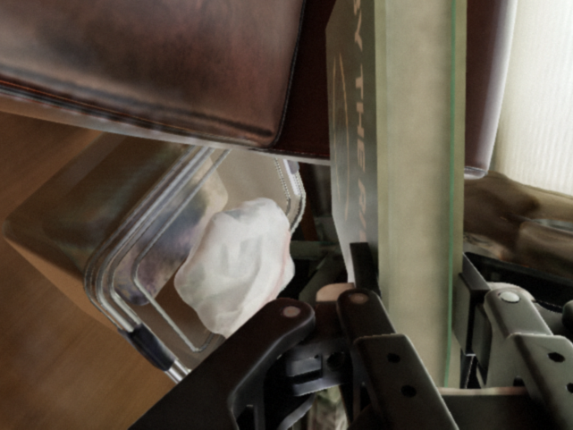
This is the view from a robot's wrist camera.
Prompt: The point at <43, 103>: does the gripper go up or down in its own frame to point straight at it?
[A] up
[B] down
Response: A

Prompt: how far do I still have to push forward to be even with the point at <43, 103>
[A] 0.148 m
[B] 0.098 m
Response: B

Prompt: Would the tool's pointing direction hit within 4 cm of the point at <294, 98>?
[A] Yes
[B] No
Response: B

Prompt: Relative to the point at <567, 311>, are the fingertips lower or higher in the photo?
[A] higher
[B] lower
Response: A

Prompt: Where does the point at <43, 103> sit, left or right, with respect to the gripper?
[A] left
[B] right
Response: A

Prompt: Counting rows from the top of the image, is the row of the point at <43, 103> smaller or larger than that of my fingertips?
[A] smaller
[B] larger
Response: A

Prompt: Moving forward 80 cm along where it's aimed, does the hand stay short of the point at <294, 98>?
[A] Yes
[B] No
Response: B

